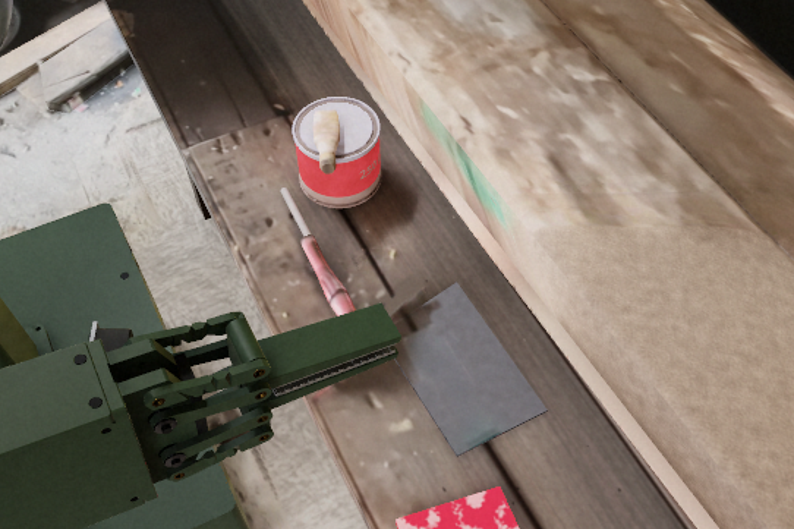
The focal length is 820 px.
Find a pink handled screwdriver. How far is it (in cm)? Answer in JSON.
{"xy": [336, 301], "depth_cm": 67.5}
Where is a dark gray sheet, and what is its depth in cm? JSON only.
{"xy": [434, 337], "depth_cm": 67.2}
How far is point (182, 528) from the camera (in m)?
0.974
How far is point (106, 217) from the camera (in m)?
1.219
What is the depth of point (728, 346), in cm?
45.4
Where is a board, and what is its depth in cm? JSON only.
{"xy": [103, 44], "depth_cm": 185.8}
